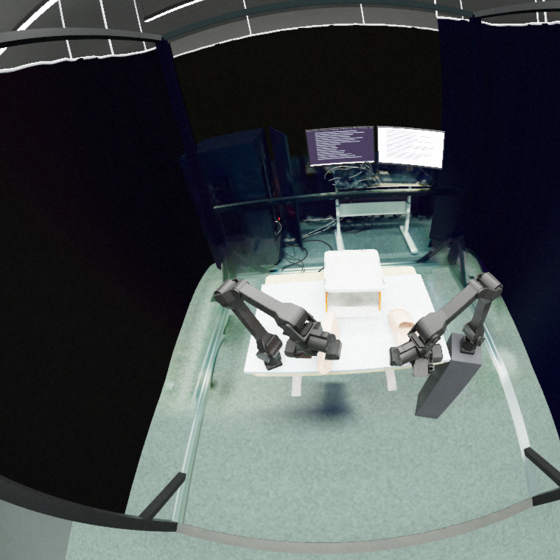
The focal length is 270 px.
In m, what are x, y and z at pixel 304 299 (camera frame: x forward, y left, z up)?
(1.274, -0.115, -0.091)

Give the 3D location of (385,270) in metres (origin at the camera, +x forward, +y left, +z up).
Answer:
(1.361, -0.549, 0.052)

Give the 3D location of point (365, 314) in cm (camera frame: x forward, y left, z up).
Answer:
(113.2, -36.9, -14.7)

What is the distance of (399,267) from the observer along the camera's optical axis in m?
1.354

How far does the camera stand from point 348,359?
3.272ft

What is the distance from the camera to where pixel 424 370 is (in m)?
0.741

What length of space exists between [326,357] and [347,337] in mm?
300

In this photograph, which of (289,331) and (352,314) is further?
(352,314)

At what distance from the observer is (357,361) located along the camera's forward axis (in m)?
0.983

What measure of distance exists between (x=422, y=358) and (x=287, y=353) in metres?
0.439

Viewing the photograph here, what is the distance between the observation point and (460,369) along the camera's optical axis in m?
0.903

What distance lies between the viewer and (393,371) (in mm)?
1528

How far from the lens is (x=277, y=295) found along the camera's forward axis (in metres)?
1.326

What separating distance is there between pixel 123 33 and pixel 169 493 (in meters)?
2.313

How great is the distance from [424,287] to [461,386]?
1.671 ft

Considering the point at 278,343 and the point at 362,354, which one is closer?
the point at 278,343

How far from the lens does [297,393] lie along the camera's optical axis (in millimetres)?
1541

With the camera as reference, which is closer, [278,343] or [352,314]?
[278,343]

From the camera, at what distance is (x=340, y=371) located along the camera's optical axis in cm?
97.7

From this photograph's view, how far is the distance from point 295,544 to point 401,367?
1.016 meters

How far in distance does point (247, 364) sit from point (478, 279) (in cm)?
88.8
